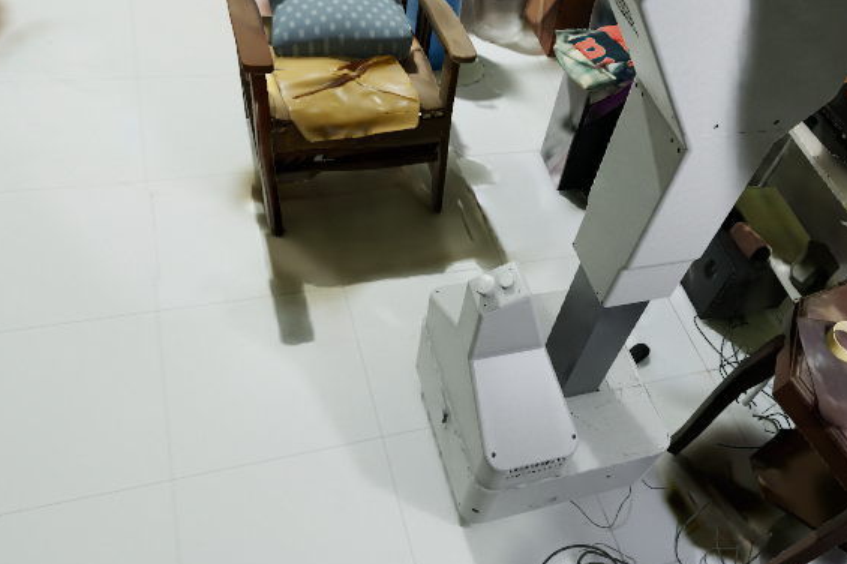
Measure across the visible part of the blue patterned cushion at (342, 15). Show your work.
Actual span ≈ 36.4 cm
Edge pixels: (271, 13), (406, 18)
Span in pixels = sqrt((406 - 271)^2 + (18 - 13)^2) = 135 px
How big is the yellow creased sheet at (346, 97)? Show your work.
Actual span ≈ 37.0 cm
Edge pixels: (279, 92), (419, 104)
Span in pixels = sqrt((419 - 279)^2 + (104 - 92)^2) = 141 px
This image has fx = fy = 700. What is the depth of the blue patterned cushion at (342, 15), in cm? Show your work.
Distance from the camera = focal length * actual span / span in pixels = 700 * 36.4 / 135 = 188.7 cm
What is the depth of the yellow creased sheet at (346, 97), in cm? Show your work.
Distance from the camera = focal length * actual span / span in pixels = 700 * 37.0 / 141 = 183.7 cm
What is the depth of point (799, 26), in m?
0.861
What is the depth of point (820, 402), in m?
1.322
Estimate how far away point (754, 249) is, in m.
2.030
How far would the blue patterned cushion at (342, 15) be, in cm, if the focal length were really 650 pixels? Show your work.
Distance from the camera = focal length * actual span / span in pixels = 650 * 36.4 / 135 = 175.3 cm
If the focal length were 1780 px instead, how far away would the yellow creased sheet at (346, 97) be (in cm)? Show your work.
Distance from the camera = focal length * actual span / span in pixels = 1780 * 37.0 / 141 = 467.1 cm
